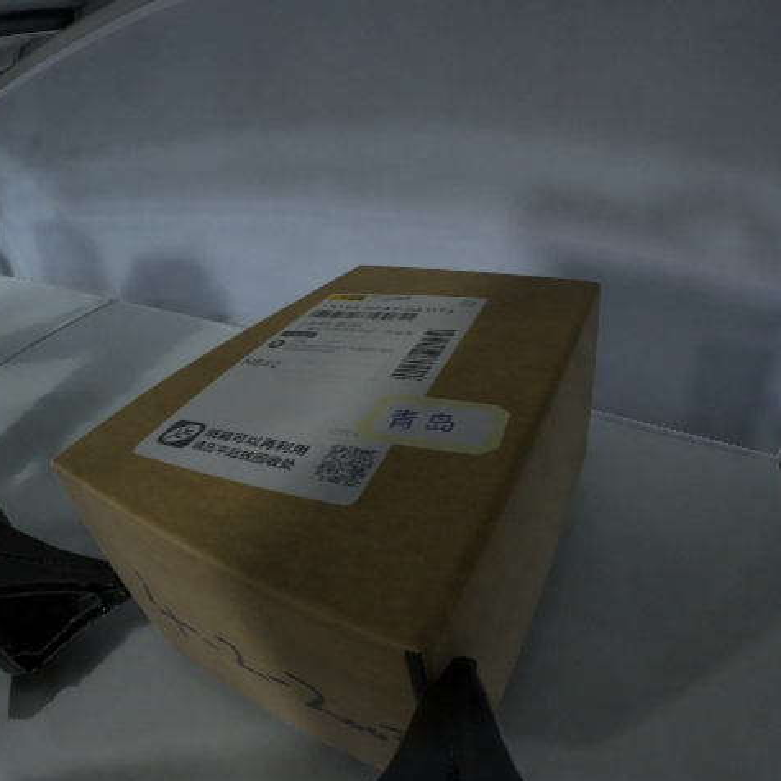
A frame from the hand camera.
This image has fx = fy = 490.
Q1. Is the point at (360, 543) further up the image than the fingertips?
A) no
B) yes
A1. B

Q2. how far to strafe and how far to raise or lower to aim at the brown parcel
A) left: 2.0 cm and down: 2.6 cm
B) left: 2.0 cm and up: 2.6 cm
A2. B

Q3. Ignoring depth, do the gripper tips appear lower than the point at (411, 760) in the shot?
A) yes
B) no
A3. B

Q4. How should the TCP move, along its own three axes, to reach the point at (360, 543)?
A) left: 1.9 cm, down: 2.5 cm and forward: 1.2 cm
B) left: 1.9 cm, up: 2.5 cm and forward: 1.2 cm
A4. B

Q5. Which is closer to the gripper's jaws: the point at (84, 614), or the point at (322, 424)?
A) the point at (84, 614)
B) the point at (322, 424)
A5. B

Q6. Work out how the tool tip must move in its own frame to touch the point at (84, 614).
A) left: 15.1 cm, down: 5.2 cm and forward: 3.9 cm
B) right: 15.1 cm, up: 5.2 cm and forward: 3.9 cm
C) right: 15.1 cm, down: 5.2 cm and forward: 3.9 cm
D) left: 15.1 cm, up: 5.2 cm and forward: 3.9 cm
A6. A

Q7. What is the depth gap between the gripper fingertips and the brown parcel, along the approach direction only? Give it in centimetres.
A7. 1.7 cm.

